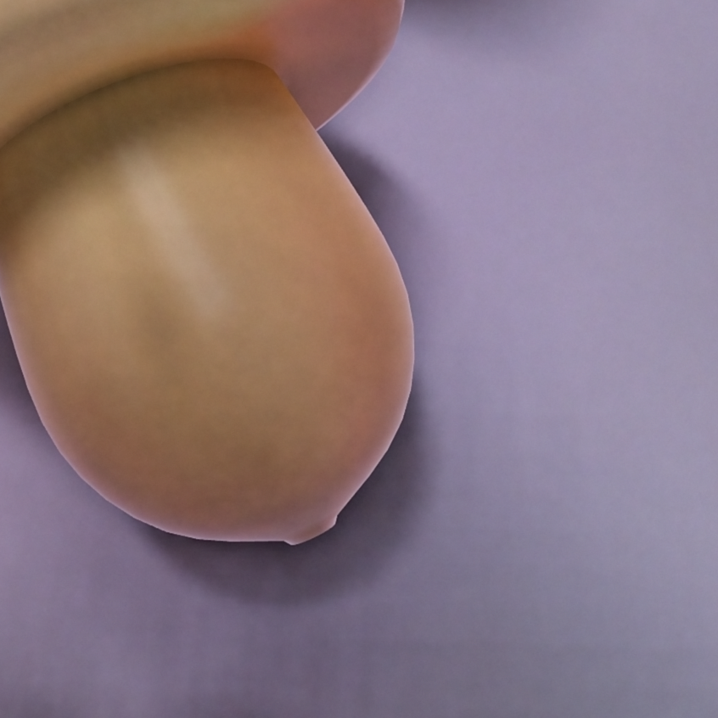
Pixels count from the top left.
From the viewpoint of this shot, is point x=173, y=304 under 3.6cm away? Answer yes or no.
No
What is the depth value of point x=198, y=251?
About 7.1cm
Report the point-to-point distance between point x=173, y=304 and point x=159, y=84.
About 2.1cm
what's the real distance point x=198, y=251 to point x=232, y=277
About 0.4cm
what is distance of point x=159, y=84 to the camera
About 7.4cm
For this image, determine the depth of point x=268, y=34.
About 7.8cm
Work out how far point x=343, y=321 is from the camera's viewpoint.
About 7.5cm
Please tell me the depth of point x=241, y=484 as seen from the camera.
About 7.5cm
